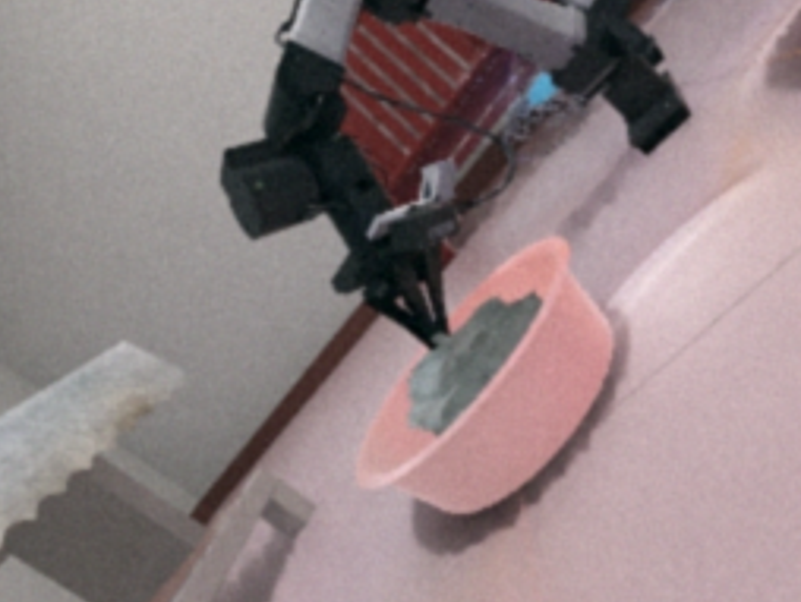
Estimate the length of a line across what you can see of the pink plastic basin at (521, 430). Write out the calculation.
True size: about 20.6 cm
Opposite edges: (410, 494), (583, 288)
Size in pixels = sqrt((583 - 410)^2 + (494 - 288)^2) = 269 px
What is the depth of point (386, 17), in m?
0.62
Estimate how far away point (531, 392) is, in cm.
36.0
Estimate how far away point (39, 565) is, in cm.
104.1
